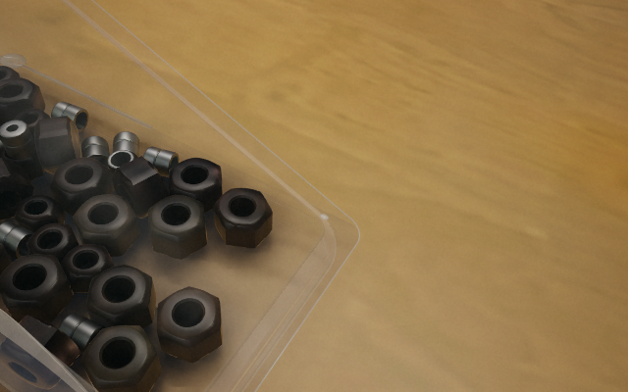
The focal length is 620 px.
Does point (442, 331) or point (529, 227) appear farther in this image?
point (529, 227)

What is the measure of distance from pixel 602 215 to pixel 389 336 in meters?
0.10

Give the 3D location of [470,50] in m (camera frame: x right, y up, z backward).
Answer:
(0.072, 0.067, -0.286)

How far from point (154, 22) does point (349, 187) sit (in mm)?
130

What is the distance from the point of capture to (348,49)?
0.28m

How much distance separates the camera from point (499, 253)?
0.21m

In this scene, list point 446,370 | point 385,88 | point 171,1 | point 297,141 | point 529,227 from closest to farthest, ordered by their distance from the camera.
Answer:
point 446,370 < point 529,227 < point 297,141 < point 385,88 < point 171,1

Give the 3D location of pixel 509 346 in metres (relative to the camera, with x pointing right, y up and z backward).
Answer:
(0.059, -0.045, -0.187)

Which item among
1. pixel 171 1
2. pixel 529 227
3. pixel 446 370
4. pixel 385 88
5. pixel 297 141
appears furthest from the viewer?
pixel 171 1

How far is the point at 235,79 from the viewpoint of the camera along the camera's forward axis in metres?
0.26

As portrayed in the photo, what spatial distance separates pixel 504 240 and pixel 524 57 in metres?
0.11

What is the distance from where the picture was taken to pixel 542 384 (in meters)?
0.18

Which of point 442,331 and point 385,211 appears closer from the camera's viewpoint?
point 442,331

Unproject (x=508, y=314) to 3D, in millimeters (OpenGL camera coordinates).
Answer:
(61, -37, -194)

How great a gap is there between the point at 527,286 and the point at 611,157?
7.8cm

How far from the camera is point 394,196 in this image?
22.4 cm

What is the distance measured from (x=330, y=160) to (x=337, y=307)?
0.208 feet

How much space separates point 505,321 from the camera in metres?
0.19

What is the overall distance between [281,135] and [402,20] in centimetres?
10.1

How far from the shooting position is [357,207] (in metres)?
0.22

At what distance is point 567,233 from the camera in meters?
0.22

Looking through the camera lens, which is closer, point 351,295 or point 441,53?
point 351,295

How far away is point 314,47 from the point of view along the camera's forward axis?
11.03 inches
